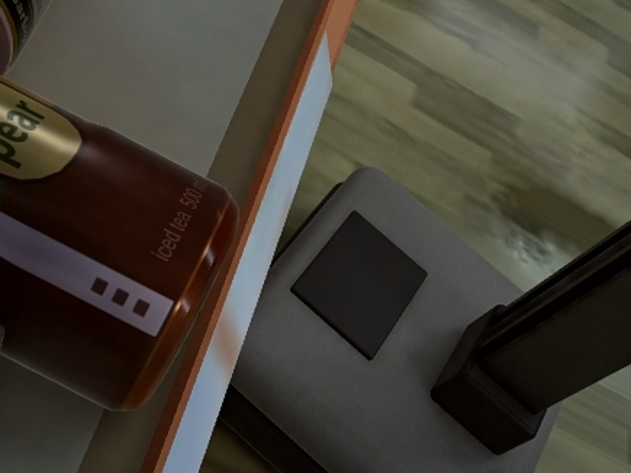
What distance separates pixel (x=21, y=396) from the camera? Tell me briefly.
Measured from the camera, pixel (x=21, y=396) is 0.9 feet away.
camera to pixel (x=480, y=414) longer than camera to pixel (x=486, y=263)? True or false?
False.
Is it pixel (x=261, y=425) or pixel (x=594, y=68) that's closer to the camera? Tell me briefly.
Looking at pixel (x=261, y=425) and pixel (x=594, y=68), the camera sits closer to pixel (x=261, y=425).
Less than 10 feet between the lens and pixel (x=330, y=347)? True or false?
True.
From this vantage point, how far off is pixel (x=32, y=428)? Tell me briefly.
The distance from the camera to pixel (x=32, y=428) is 0.9 feet.
